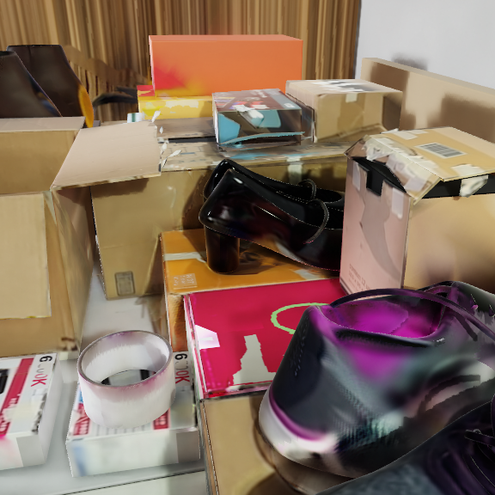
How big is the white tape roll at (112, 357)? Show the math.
Actual span ≈ 7.6 cm
Edges: (80, 387), (174, 371)
Apparent span = sqrt((174 - 80)^2 + (387 - 371)^2) = 95 px
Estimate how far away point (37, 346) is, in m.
0.556
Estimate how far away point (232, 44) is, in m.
0.915
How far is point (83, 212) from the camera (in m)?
0.701
